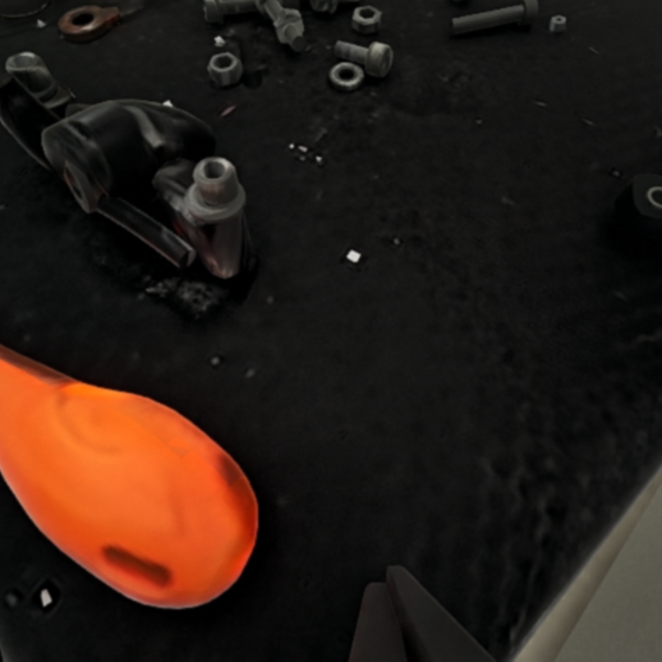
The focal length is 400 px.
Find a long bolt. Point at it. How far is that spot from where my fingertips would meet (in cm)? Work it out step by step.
Where the fingertips would meet: pixel (384, 604), depth ≈ 7.3 cm
Long bolt: pixel (520, 11), depth ≈ 15.1 cm
Forward = object depth - fingertip depth = 15.1 - 7.3 = 7.8 cm
Right of the fingertips ≈ 6.2 cm
Down from the fingertips ≈ -17.2 cm
Distance = √(forward² + right² + down²) = √(7.8² + 6.2² + (-17.2)²) = 19.9 cm
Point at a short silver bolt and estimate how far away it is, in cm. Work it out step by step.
Position in the image: (379, 55)
Edge pixels: (334, 47), (391, 63)
Size in the image = √((391 - 334)² + (63 - 47)²) = 59 px
Physical size ≈ 2.2 cm
Depth = focal length × physical size / size in the image = 400 × 2.2 / 59 = 14.9 cm
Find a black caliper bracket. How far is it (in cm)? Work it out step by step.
Position in the image: (112, 137)
Edge pixels: (92, 211), (156, 103)
Size in the image = √((156 - 92)² + (211 - 103)²) = 126 px
Physical size ≈ 3.2 cm
Depth = focal length × physical size / size in the image = 400 × 3.2 / 126 = 10.2 cm
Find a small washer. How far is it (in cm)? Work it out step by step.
Position in the image: (335, 75)
Edge pixels: (328, 76), (363, 76)
Size in the image = 363 - 328 = 35 px
Physical size ≈ 1.3 cm
Depth = focal length × physical size / size in the image = 400 × 1.3 / 35 = 14.9 cm
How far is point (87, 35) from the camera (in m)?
0.154
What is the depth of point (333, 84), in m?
0.144
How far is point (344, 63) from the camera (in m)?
0.146
